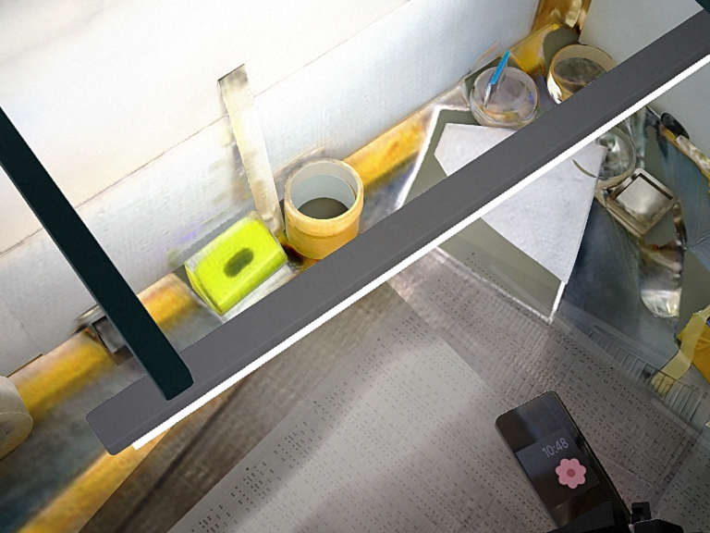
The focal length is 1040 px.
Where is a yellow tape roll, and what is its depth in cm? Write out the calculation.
Position in the image: (328, 229)
Opposite edges: (284, 197), (363, 197)
Span in the image = 363 - 284 = 79 px
True span ≈ 8.6 cm
Depth = focal length × true span / span in the image = 1040 × 8.6 / 79 = 113.2 cm
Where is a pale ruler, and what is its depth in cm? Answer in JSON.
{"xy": [243, 110], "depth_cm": 99.5}
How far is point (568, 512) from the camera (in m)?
1.045
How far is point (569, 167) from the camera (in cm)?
121.6
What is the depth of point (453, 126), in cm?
125.3
